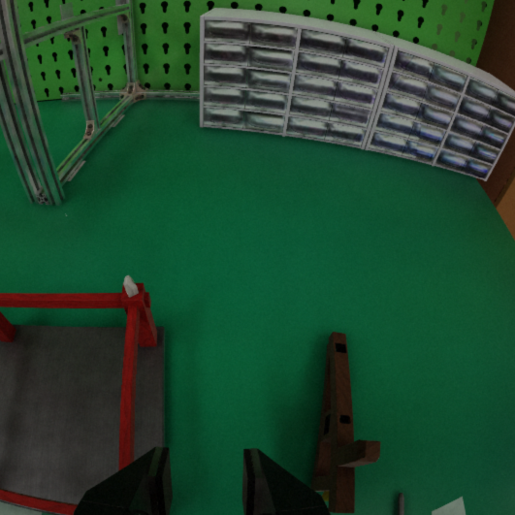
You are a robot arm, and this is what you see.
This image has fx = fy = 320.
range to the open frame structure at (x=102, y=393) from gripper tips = 18 centimetres
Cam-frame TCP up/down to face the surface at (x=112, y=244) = up
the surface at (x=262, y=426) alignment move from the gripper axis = 4 centimetres to the right / 5 centimetres down
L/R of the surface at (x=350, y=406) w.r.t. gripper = right
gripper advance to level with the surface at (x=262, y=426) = 14 centimetres
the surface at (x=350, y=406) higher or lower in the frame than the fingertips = higher
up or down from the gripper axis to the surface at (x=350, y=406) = down
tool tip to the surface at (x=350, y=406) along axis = 11 centimetres
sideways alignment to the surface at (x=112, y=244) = 13 centimetres to the left
